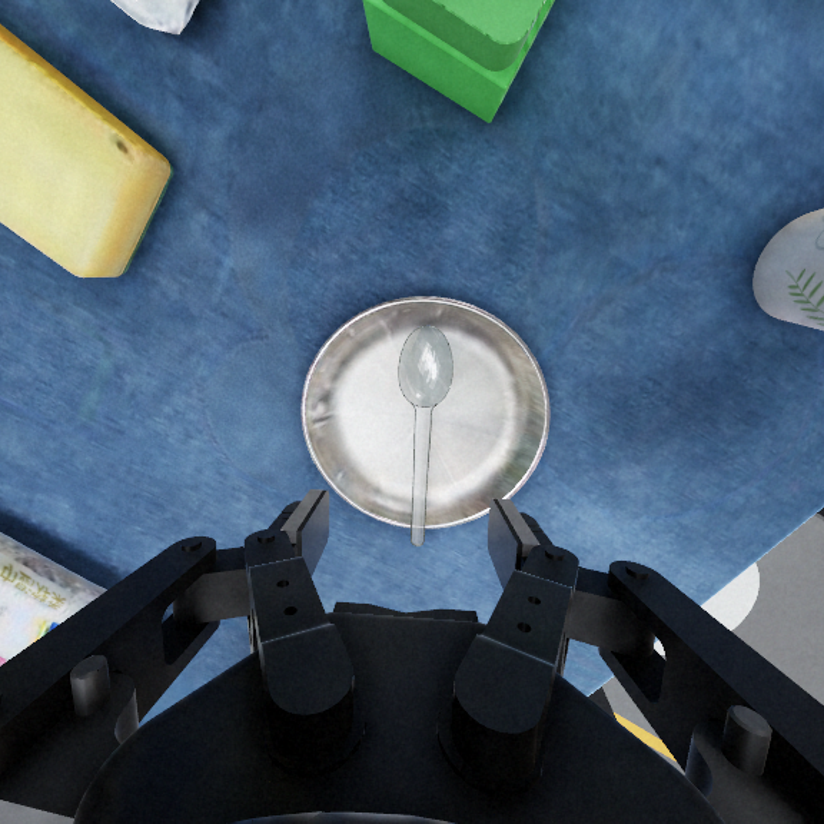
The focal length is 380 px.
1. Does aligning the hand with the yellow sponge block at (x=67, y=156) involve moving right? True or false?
False.
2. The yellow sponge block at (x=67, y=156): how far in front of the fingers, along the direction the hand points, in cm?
About 3.4 cm.
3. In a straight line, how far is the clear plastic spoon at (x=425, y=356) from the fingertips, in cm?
About 9.8 cm.
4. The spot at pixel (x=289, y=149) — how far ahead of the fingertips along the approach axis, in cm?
About 6.2 cm.
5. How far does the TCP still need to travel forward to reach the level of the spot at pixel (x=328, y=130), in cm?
About 6.1 cm.
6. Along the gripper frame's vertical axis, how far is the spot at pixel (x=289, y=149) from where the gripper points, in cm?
Up by 16.2 cm.
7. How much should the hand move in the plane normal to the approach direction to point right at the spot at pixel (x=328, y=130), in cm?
Left by 4.0 cm, up by 16.9 cm.
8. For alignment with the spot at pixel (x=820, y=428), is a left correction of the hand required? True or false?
False.
